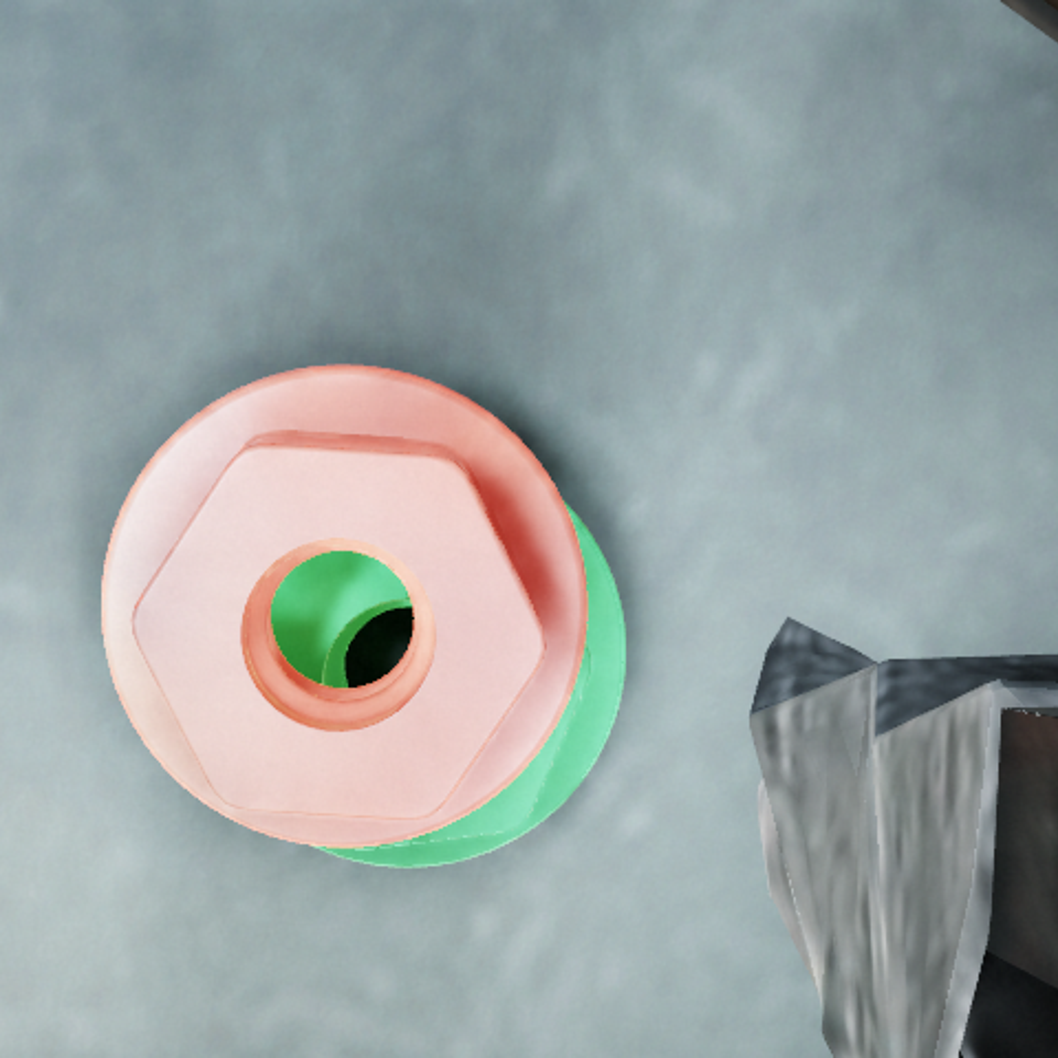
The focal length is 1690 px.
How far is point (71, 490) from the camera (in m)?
0.133
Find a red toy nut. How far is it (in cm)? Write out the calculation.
Location: (170, 627)
Endpoints: (101, 606), (588, 606)
Apparent size = 588 - 101 = 487 px
True size ~ 3.4 cm
Depth = focal length * true size / apparent size = 1690 * 3.4 / 487 = 11.8 cm
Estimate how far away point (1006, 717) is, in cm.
6.1
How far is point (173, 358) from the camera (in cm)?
13.2
